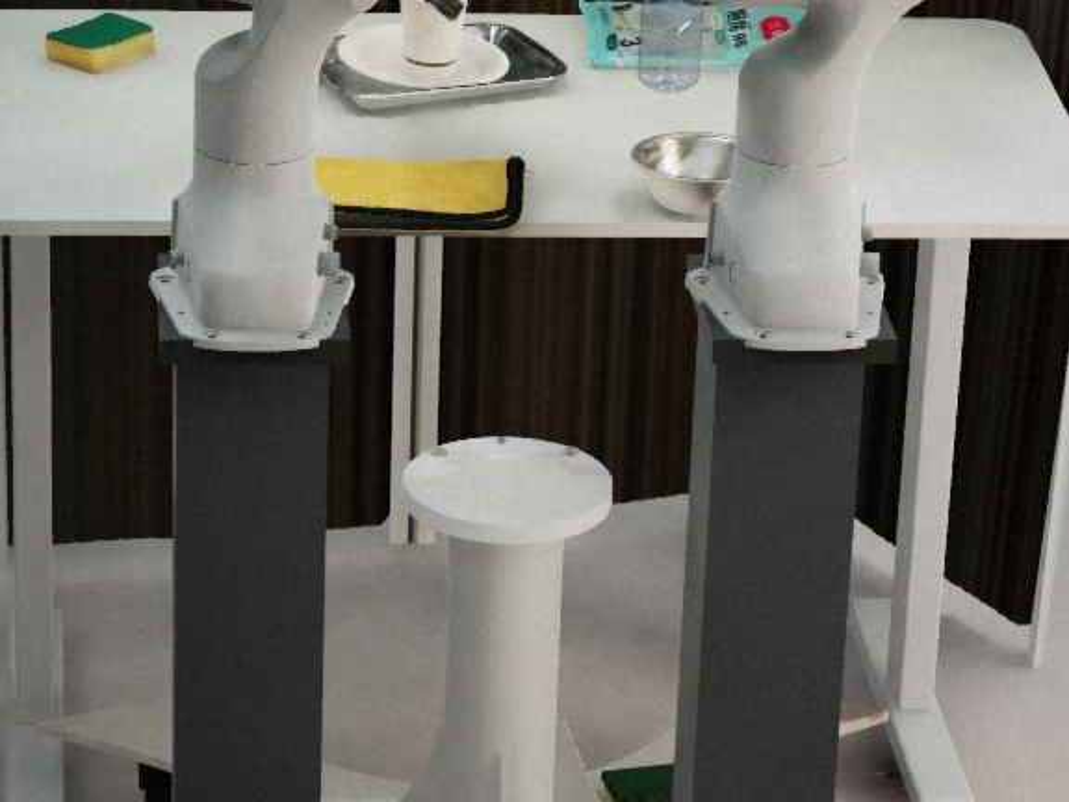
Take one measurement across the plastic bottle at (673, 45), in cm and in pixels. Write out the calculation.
Real size ≈ 6.1 cm
Edges: (640, 43), (701, 47)
Apparent size = sqrt((701 - 640)^2 + (47 - 43)^2) = 61 px
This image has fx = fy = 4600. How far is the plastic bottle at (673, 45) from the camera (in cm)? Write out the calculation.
Depth = focal length * real size / apparent size = 4600 * 6.1 / 61 = 460.0 cm
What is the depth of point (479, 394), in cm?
537.3
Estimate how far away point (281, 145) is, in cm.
416.2
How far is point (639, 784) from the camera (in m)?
4.699
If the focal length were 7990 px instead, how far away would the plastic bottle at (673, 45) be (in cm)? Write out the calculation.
Depth = focal length * real size / apparent size = 7990 * 6.1 / 61 = 799.0 cm
